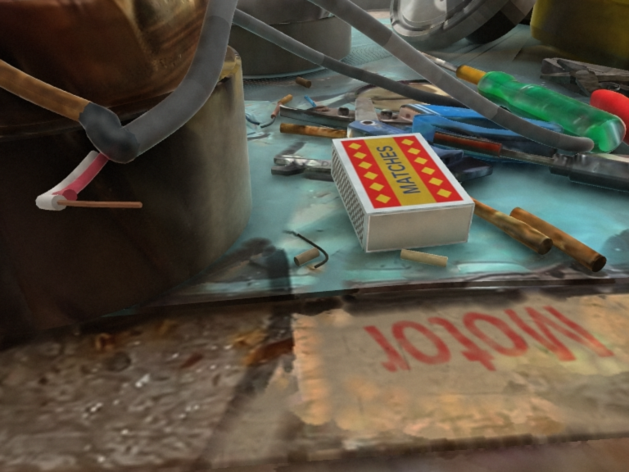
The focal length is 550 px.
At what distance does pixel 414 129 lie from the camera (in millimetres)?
237

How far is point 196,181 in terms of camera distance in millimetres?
144

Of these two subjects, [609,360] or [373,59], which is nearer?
[609,360]

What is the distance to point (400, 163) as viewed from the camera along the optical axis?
0.18 m

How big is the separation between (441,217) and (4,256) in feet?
0.37

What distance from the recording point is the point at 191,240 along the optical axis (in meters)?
0.15

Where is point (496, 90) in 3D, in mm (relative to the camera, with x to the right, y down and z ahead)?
(89, -71, 270)

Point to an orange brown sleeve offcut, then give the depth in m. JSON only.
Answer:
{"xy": [516, 231], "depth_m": 0.166}

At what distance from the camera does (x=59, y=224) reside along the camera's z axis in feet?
0.41

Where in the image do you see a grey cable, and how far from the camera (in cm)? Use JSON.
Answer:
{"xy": [211, 47], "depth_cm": 13.0}

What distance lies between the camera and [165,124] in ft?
0.37

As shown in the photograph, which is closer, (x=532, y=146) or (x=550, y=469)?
(x=550, y=469)

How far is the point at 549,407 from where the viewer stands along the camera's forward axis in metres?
0.12

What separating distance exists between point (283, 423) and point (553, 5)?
37.2cm

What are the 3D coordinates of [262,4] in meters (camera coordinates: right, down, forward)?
(-0.040, -0.176, 0.422)

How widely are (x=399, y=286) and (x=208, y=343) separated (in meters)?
0.05

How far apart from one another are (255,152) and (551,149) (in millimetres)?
117

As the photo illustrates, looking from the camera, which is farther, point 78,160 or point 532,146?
point 532,146

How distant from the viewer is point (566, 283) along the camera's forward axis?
154mm
